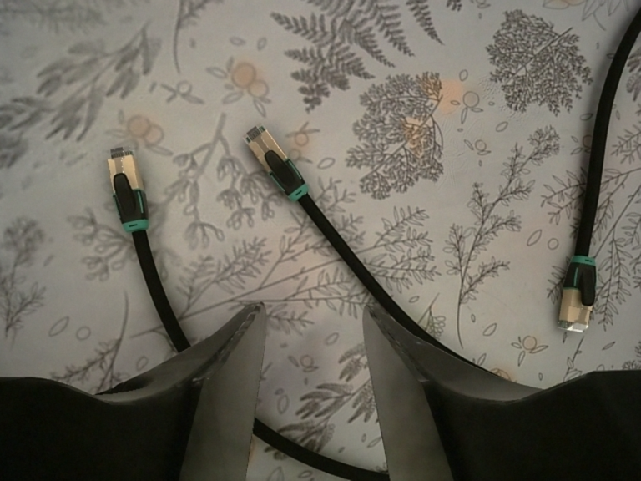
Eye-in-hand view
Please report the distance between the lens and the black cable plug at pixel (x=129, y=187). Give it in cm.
Approximately 17.3 cm
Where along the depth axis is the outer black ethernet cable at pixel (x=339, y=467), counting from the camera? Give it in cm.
Approximately 18.5 cm
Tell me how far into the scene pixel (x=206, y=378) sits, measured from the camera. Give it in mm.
Approximately 77 mm
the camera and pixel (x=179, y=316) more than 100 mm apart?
Yes
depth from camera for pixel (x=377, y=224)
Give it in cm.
Approximately 19.9 cm
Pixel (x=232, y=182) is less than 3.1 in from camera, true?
No
